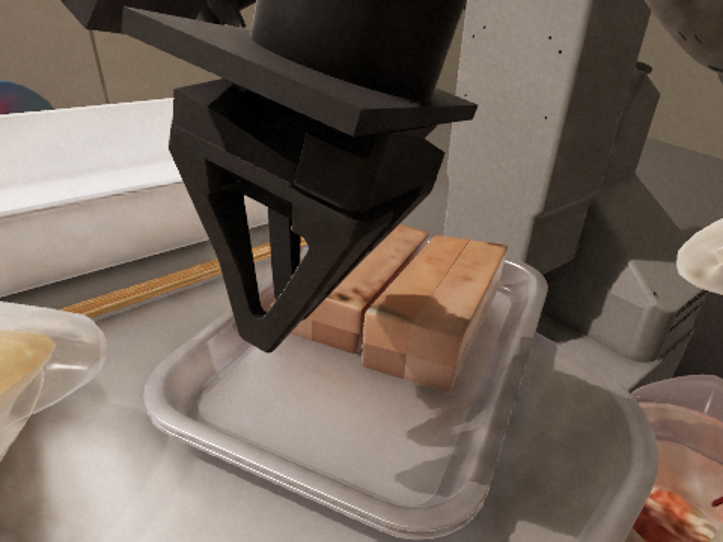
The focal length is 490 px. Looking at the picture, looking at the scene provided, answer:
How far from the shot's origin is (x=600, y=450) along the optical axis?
0.264 metres

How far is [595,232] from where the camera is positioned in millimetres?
800

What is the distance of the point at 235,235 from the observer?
0.545 feet

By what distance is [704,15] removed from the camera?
0.227 metres

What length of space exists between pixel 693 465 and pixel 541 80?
589 mm

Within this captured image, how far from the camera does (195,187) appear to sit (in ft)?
0.505

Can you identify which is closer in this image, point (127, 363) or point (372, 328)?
point (372, 328)

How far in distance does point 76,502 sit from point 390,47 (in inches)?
9.59

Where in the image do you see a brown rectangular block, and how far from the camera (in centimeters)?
(395, 303), 28.8 centimeters

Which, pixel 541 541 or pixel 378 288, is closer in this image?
pixel 541 541

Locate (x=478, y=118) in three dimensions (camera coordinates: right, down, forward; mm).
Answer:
(165, -216, 686)

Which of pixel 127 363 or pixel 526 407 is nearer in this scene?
pixel 526 407

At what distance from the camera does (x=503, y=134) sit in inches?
25.94

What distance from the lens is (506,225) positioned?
2.301 ft

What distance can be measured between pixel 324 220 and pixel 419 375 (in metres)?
0.182

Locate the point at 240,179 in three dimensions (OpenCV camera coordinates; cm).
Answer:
(-3.6, -2.7, 15.0)

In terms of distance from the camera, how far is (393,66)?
5.09 inches

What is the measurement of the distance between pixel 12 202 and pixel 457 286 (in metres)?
0.454
